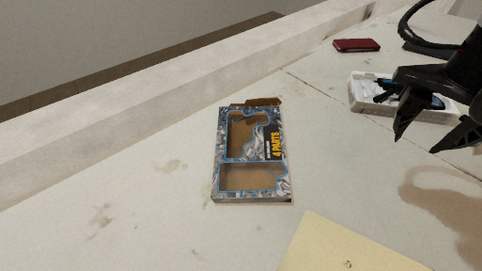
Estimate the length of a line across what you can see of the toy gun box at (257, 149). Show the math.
Physical size: about 15.3 cm
Opposite edges: (215, 150), (284, 149)
Size in pixels = sqrt((284 - 215)^2 + (150 - 149)^2) = 69 px
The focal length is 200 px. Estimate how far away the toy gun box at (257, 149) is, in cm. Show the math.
Distance = focal length * physical size / size in pixels = 200 * 15.3 / 69 = 44.3 cm
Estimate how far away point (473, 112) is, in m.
0.187
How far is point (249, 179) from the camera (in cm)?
42.7
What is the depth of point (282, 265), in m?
0.323
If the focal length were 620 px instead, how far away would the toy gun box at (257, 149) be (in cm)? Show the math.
Distance = focal length * physical size / size in pixels = 620 * 15.3 / 69 = 137.5 cm
